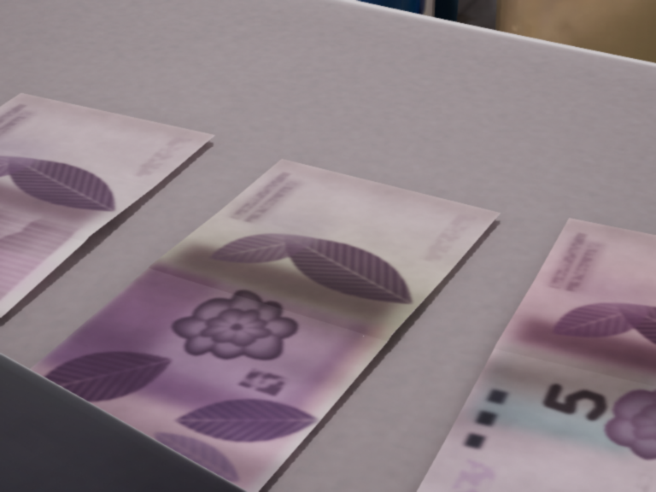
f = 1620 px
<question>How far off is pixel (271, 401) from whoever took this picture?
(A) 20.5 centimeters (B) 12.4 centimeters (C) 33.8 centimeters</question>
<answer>C</answer>
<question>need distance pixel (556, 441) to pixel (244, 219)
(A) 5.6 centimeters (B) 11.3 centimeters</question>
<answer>B</answer>
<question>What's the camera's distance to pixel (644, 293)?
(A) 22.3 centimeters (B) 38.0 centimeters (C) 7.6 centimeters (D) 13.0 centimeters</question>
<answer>B</answer>
